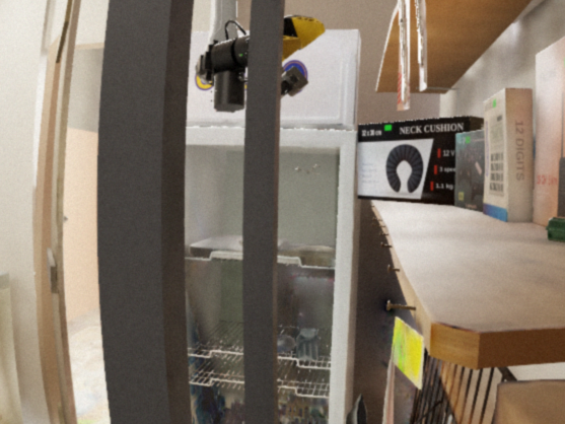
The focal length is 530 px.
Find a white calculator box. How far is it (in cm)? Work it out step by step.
Pixel: (513, 130)
Endpoints: (508, 88), (508, 222)
Size in the image = 222 − 88 = 134 px
True size ≈ 19.4 cm
Distance = focal length × true size ÷ size in the image = 530 × 19.4 ÷ 134 = 76.7 cm
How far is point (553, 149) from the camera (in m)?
0.651
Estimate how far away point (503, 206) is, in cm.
75.6
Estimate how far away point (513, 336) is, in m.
0.223
